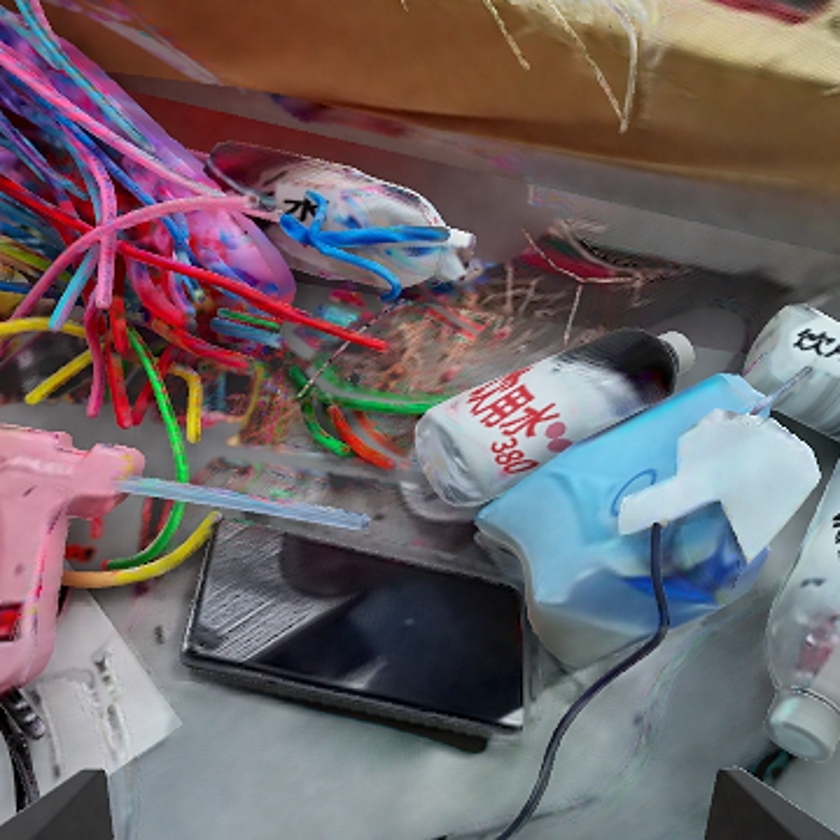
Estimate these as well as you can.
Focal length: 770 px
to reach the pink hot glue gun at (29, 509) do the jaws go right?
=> no
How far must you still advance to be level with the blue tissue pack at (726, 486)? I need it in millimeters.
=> around 240 mm
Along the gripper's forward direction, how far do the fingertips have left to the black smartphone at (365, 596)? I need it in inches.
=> around 9.2 in
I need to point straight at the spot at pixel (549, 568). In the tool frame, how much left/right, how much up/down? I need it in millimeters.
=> right: 60 mm; down: 86 mm
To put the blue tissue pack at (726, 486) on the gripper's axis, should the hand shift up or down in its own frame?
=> down
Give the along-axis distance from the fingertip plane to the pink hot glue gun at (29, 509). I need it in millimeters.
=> around 214 mm
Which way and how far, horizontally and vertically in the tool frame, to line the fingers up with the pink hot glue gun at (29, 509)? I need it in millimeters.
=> left: 161 mm; down: 54 mm
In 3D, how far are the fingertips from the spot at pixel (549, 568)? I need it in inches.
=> around 9.5 in
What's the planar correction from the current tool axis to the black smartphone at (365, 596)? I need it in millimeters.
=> left: 23 mm; down: 110 mm
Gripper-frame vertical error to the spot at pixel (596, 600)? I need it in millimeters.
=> down: 102 mm
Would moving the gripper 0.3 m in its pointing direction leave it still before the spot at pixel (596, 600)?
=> no
